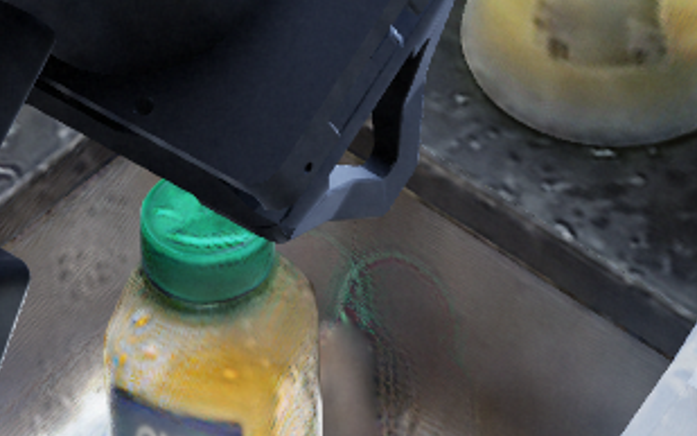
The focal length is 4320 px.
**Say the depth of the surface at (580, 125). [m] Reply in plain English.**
Close to 1.24 m.

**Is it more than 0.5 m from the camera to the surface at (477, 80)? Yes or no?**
Yes.

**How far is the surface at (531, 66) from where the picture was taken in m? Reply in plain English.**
Its depth is about 1.24 m.

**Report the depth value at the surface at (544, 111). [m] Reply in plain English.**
1.24 m from the camera.

